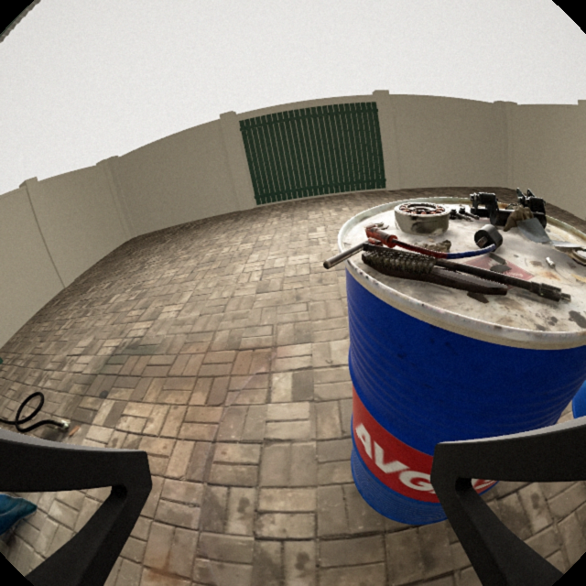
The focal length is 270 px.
Question: From where this photo was taken, how far away is the blue cable at (x=468, y=255) in centimeters?
Answer: 33.1

Question: the depth at the black cylindrical component at (x=482, y=241) in centimeters?
Answer: 36.6

Question: Find the real distance, not the image one, between the stator at (x=415, y=216) and the blue cable at (x=468, y=255). Measure in centimeters.
Answer: 14.7

Question: How far do you reckon the wire brush at (x=418, y=270) is from the dirty tan cloth at (x=526, y=213) in centimeters?
Answer: 37.7

Question: What's the depth of the stator at (x=415, y=216) in this frame in centimeters?
Answer: 44.7

Question: Say the depth of the dirty tan cloth at (x=526, y=213). Measure in centimeters.
Answer: 41.0

Question: The black shock absorber assembly at (x=494, y=215) is how far from the camera in centimeters?
Answer: 44.8

Question: how far between the black cylindrical component at (x=482, y=241) and the black shock absorber assembly at (x=494, y=215)
Measure in centimeters.
Answer: 16.4

